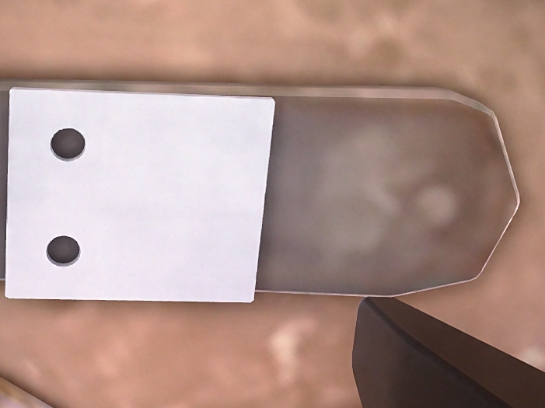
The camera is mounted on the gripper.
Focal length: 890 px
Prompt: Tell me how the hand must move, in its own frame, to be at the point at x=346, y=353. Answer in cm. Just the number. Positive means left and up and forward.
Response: -3.9, -3.1, 4.5

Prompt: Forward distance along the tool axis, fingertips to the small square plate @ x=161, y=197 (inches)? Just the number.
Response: 1.4

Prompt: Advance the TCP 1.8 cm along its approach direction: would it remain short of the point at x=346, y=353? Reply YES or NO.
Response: YES

